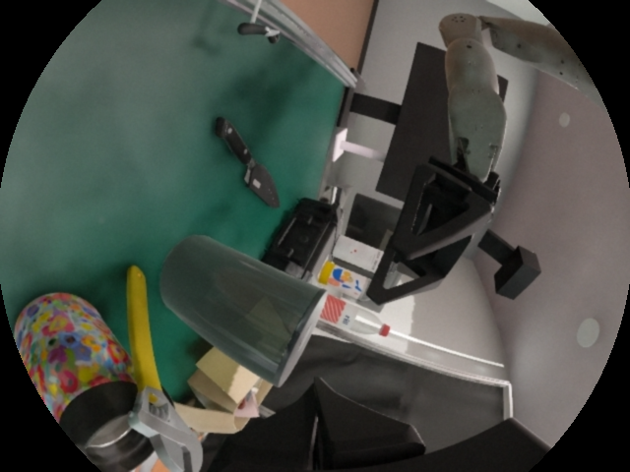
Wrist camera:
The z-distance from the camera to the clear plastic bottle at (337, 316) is 0.492 m.
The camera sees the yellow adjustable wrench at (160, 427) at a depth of 0.069 m.
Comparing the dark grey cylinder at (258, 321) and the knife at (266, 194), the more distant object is the knife.
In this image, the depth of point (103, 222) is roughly 0.132 m.
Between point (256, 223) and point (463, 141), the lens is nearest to point (463, 141).
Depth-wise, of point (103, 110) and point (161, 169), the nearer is point (103, 110).
